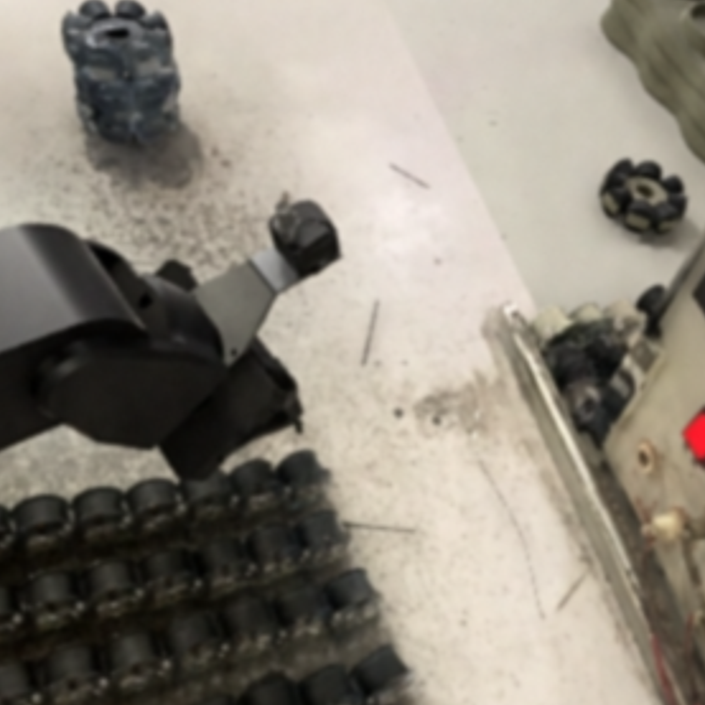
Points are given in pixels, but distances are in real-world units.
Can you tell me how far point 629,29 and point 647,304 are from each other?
0.448m

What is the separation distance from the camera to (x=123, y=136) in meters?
0.714

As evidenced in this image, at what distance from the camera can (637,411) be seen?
1.666 ft

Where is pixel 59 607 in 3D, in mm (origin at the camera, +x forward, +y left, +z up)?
(444, 154, -136)

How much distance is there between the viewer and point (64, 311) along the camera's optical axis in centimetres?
30.7

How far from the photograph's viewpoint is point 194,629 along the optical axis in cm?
43.8

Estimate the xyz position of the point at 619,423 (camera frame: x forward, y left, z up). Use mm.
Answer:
(531, -186, -50)

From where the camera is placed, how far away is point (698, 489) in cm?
45.4

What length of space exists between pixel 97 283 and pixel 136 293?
0.039m

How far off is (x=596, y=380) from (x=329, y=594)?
0.281 metres

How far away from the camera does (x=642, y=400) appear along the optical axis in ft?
1.643

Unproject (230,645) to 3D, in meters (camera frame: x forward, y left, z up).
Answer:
(0.434, 0.064, -0.157)

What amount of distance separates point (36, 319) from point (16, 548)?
22.2 cm

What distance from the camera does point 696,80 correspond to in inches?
32.05

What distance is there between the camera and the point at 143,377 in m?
0.335

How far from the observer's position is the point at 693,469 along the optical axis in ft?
1.498
